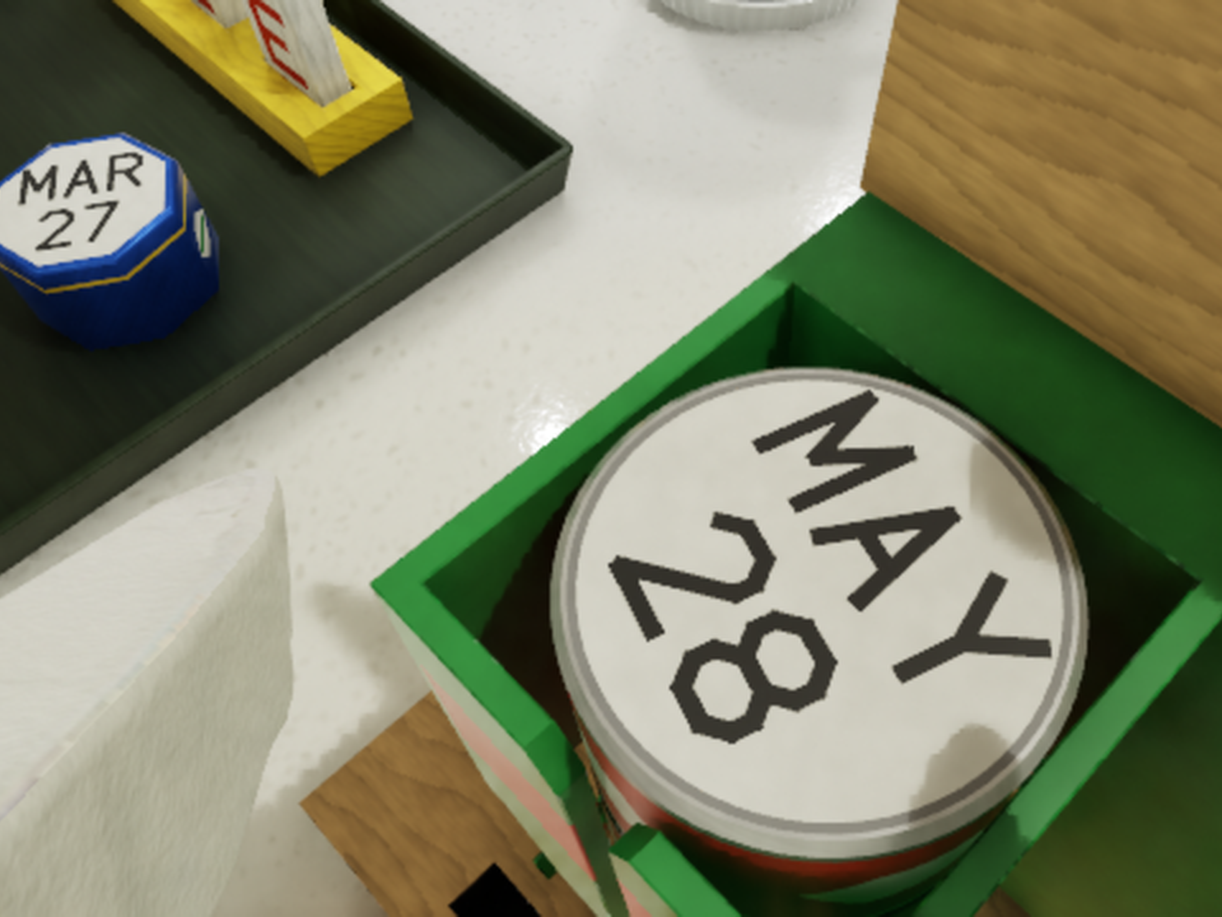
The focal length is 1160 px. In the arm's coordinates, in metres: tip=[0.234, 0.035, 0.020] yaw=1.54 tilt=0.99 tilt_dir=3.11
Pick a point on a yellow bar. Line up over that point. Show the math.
Yellow bar: at (344, 123)
Going straight down, the gripper lands at: (802, 737)
Gap right in the picture: about -0.131 m
Gap up in the picture: about 0.265 m
Picture right, in the arm's axes = (cos(yaw), sin(yaw)) = (cos(1.54), sin(1.54)) = (0.031, 1.000)
Picture up, in the arm's axes = (-sin(yaw), cos(yaw)) = (-1.000, 0.031)
Move = gap right * picture right + gap up * picture up = -0.131 * (0.031, 1.000) + 0.265 * (-1.000, 0.031) = (-0.269, -0.123) m
Target = tip + move = (0.234, 0.035) + (-0.269, -0.123) = (-0.035, -0.088) m
Length of the move = sqrt((-0.269)^2 + (-0.123)^2) = 0.296 m
Lined up to begin with (within 0.02 m)? 0.296 >= 0.02, so no
